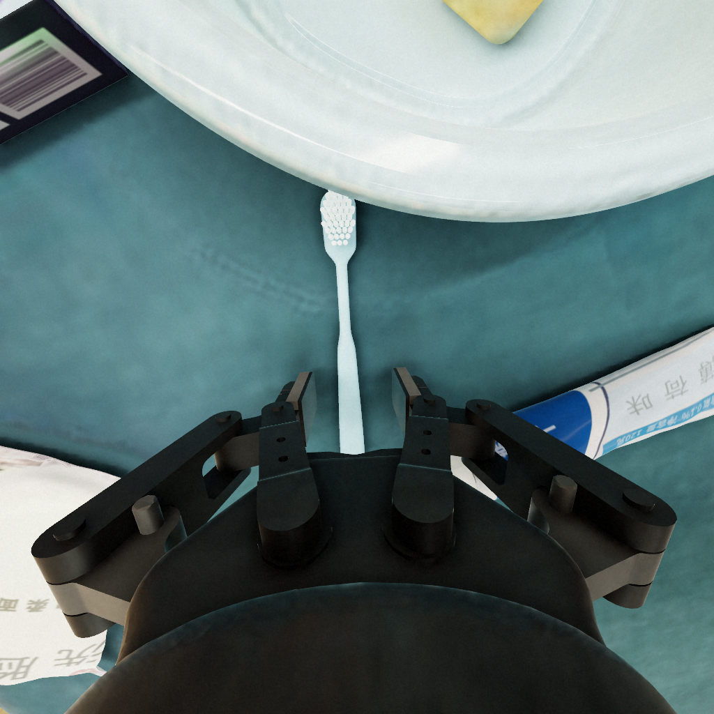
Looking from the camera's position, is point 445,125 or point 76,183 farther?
point 76,183

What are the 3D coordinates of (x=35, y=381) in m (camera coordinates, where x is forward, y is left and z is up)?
(0.158, 0.175, -0.013)

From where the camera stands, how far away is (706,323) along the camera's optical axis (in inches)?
6.48

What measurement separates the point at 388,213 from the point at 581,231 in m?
0.099

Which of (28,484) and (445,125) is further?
(28,484)

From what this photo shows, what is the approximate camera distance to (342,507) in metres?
0.066

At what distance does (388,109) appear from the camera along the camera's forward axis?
0.197 feet

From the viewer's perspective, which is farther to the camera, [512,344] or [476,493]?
[512,344]

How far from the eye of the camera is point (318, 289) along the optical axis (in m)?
0.150

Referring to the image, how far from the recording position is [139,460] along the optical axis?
17.6 cm

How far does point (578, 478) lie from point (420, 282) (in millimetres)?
108

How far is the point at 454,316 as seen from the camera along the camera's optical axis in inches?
6.19

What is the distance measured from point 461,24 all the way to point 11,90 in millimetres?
172

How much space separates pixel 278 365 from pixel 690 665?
0.457m

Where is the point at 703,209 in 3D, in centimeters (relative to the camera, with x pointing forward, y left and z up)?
(14.6, -17.5, 7.4)

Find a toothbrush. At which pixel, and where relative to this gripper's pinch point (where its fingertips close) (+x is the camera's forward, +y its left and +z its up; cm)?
[353,440], offset (1.6, 0.1, -3.1)

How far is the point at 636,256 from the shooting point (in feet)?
0.497

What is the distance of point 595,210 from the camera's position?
70 millimetres
